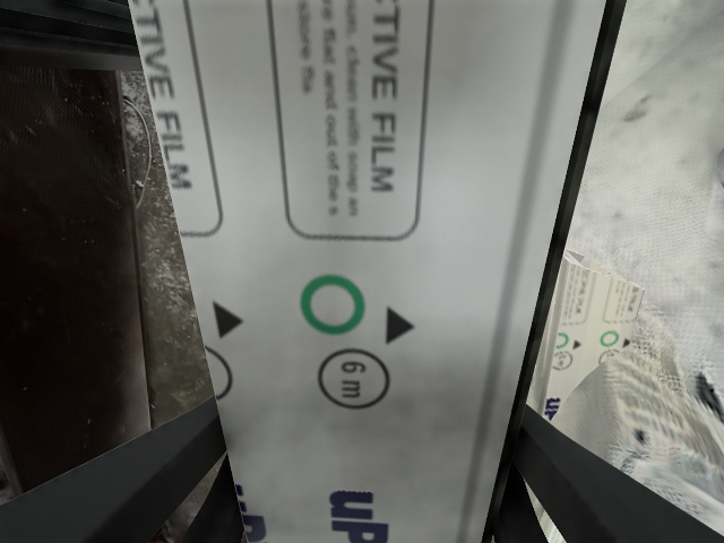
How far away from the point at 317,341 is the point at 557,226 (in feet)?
0.137

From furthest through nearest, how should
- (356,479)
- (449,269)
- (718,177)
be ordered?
(718,177) → (356,479) → (449,269)

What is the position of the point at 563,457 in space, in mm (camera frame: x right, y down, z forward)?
(34, 32, 66)

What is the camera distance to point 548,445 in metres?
0.070

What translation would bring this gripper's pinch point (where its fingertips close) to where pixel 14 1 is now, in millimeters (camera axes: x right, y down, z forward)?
(-335, -290, 257)

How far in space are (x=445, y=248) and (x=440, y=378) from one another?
0.025 m

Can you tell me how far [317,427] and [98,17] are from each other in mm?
618

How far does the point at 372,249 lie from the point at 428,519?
66 mm

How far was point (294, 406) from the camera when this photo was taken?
0.240 feet

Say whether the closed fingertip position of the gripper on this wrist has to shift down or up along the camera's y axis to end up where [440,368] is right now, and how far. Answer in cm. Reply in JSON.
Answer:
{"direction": "up", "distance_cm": 1.6}

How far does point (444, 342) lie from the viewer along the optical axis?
65 millimetres

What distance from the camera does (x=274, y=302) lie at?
63mm

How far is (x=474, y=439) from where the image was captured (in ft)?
0.243

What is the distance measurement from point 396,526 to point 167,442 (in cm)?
5.4

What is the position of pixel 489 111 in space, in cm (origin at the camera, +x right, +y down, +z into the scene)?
(1.6, -2.0, 4.9)

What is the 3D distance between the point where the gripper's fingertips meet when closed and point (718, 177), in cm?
24.0

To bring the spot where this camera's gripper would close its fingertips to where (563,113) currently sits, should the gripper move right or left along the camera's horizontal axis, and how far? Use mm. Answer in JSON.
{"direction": "right", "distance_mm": 22}

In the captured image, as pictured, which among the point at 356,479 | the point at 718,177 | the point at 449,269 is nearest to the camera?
the point at 449,269

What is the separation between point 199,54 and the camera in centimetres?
4.8

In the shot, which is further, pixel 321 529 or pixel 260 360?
pixel 321 529

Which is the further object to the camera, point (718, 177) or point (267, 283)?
point (718, 177)

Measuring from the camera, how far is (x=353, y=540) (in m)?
0.091

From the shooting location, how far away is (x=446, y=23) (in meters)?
0.045

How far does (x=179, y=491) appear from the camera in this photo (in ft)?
0.213

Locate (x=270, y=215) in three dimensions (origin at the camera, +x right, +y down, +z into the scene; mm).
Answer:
(-13, -8, 57)

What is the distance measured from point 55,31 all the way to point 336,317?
1.700 ft

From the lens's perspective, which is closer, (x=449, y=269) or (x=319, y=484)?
(x=449, y=269)
